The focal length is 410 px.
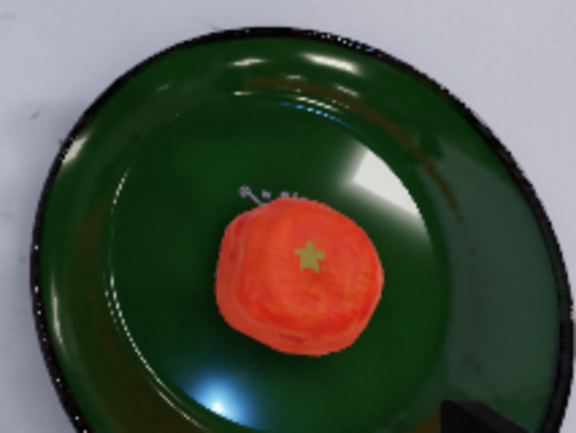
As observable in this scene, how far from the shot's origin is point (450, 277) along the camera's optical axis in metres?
0.23

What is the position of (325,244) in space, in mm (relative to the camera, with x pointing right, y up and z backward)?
(10, -9, -164)

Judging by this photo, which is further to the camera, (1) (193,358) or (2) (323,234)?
(1) (193,358)

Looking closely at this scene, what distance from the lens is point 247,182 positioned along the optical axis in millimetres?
215

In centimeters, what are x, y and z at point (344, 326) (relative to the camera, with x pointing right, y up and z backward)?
(1.5, -3.6, -16.1)

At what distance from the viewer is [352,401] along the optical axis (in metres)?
0.20

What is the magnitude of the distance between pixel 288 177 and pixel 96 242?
0.10 m

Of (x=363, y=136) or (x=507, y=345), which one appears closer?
(x=507, y=345)

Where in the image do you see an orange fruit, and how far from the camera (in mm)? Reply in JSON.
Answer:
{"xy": [269, 277], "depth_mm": 154}

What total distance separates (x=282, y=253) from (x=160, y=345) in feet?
0.25

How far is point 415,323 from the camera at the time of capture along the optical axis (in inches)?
8.75

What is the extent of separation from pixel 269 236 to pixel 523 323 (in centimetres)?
11.8

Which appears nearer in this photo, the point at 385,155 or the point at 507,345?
the point at 507,345

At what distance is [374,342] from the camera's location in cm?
21.4

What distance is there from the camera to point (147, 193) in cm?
19.8

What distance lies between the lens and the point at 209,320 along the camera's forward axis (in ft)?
0.64

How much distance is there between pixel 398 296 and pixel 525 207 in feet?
0.22

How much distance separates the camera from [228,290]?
17.2 centimetres
